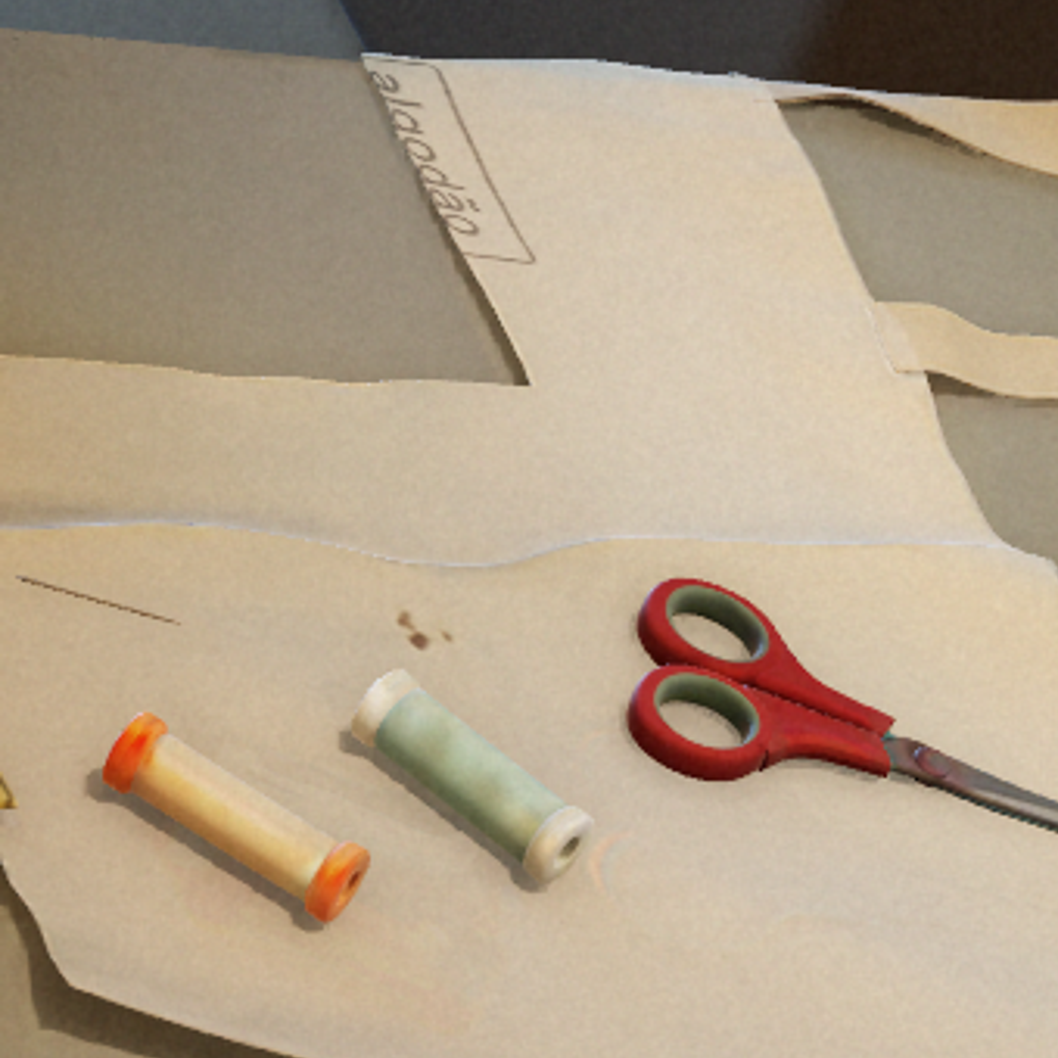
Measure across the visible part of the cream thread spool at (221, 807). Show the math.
Physical size: about 6.0 cm
Edge pixels: (116, 740), (355, 892)
Size in pixels = sqrt((355 - 116)^2 + (892 - 740)^2) = 283 px
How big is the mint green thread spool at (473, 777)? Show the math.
Physical size: about 5.8 cm
Edge pixels: (367, 693), (576, 858)
Size in pixels = sqrt((576 - 367)^2 + (858 - 693)^2) = 266 px
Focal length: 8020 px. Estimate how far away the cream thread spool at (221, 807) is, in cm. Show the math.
Depth = focal length * physical size / size in pixels = 8020 * 6.0 / 283 = 170.0 cm
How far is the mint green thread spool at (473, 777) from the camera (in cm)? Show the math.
Depth = focal length * physical size / size in pixels = 8020 * 5.8 / 266 = 174.9 cm
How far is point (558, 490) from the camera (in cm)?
186.2
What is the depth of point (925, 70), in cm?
324.0
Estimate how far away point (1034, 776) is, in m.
1.842
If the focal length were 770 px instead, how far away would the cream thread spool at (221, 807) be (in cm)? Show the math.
Depth = focal length * physical size / size in pixels = 770 * 6.0 / 283 = 16.3 cm
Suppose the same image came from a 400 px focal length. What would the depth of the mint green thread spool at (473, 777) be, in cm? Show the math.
Depth = focal length * physical size / size in pixels = 400 * 5.8 / 266 = 8.7 cm
